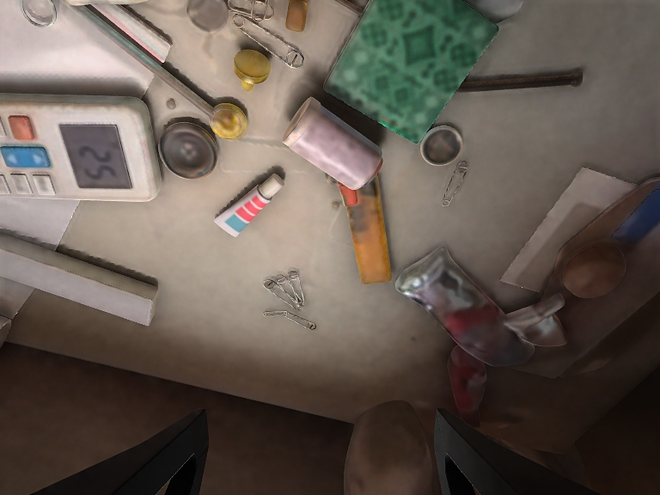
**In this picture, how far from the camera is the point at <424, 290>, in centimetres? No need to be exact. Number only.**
31

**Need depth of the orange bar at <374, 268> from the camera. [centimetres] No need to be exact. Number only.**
31

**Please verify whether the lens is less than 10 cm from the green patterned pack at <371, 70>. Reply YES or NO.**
NO

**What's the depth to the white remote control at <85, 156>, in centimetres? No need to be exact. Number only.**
25

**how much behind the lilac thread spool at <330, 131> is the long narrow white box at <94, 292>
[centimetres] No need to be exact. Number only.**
8

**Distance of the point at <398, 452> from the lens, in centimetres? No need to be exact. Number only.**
33

